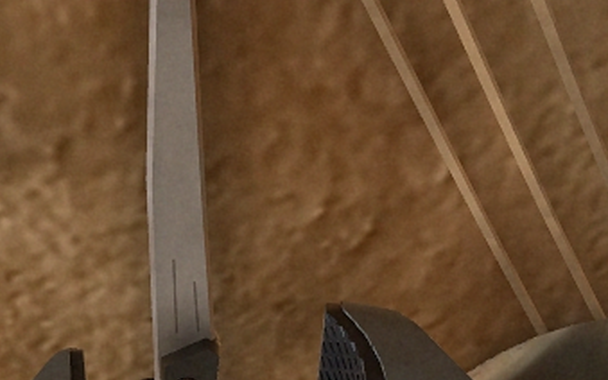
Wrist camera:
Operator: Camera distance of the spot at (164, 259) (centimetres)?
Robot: 12.2 centimetres
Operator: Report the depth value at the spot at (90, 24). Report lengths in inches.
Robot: 4.1 inches
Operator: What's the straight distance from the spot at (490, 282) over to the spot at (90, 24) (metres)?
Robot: 0.099 metres
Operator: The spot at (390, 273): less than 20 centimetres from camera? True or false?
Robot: true
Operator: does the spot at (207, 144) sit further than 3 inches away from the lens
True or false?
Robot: true
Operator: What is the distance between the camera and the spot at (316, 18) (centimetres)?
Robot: 11.3 centimetres
